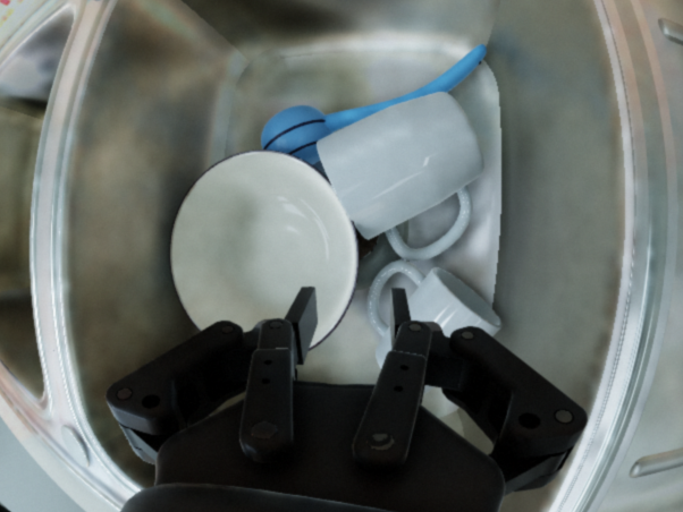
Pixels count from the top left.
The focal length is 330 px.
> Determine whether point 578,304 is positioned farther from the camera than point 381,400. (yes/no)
Yes
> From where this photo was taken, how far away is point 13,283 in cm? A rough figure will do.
~40 centimetres
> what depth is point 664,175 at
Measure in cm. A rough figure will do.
~8 centimetres
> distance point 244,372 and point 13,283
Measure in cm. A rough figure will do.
~65 centimetres
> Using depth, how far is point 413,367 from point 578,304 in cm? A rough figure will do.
~8 centimetres
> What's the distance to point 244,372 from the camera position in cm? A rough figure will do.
~12 centimetres
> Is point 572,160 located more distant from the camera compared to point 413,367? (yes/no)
Yes
